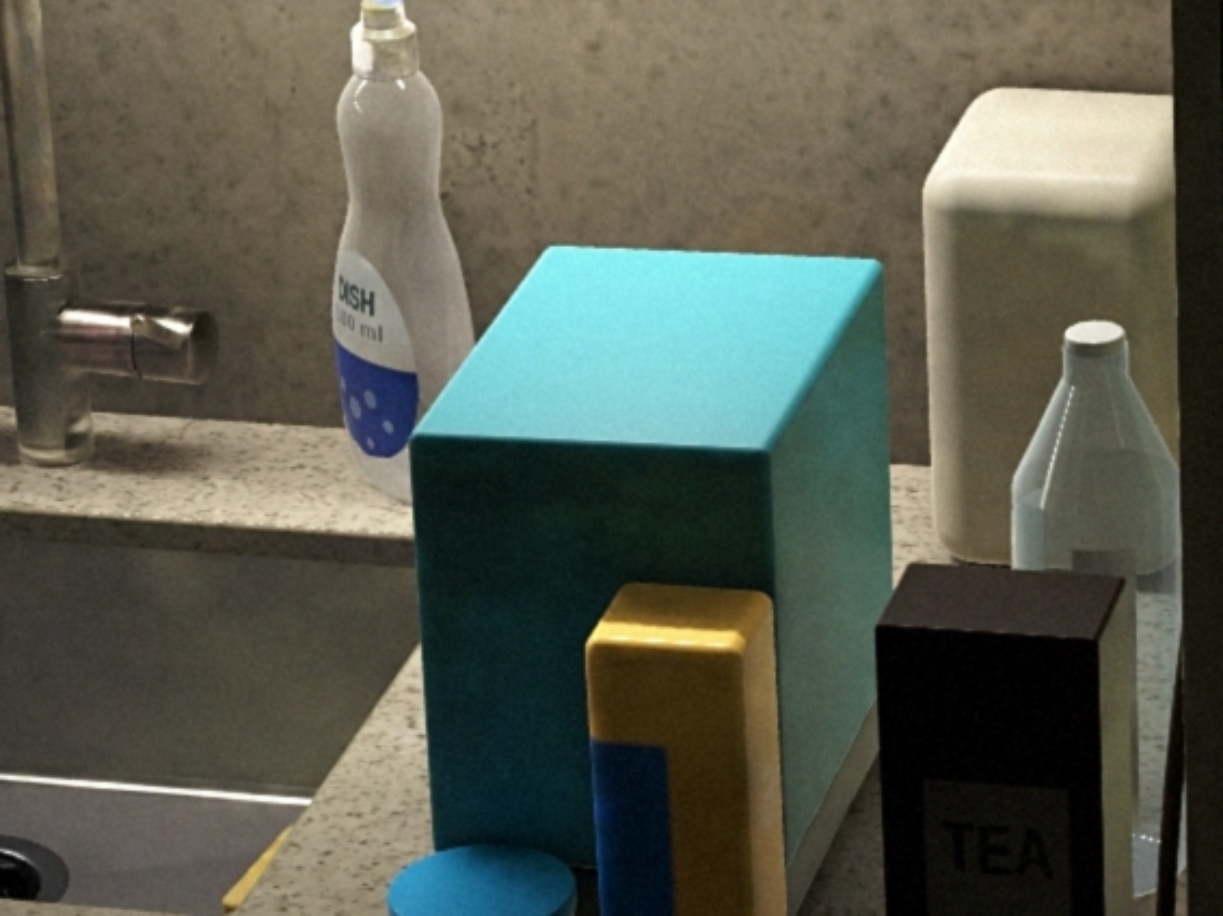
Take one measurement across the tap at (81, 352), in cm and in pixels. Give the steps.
True span ~ 10.8 cm
Opposite edges: (73, 257), (91, 455)
Span in pixels = sqrt((91 - 73)**2 + (455 - 257)**2) = 199 px
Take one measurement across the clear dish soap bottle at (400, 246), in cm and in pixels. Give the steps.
True span ~ 6.1 cm
Opposite edges: (337, 253), (453, 241)
Span in pixels = sqrt((453 - 337)**2 + (253 - 241)**2) = 117 px
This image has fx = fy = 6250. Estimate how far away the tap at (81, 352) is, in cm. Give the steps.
Depth = focal length * true span / span in pixels = 6250 * 10.8 / 199 = 339.2 cm
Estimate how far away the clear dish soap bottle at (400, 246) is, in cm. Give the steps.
Depth = focal length * true span / span in pixels = 6250 * 6.1 / 117 = 325.9 cm
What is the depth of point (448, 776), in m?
2.733
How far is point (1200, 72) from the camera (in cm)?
233.0
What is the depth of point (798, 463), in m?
2.690
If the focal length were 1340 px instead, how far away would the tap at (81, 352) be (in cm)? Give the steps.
Depth = focal length * true span / span in pixels = 1340 * 10.8 / 199 = 72.7 cm
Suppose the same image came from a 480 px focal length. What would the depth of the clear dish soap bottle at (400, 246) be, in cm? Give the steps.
Depth = focal length * true span / span in pixels = 480 * 6.1 / 117 = 25.0 cm
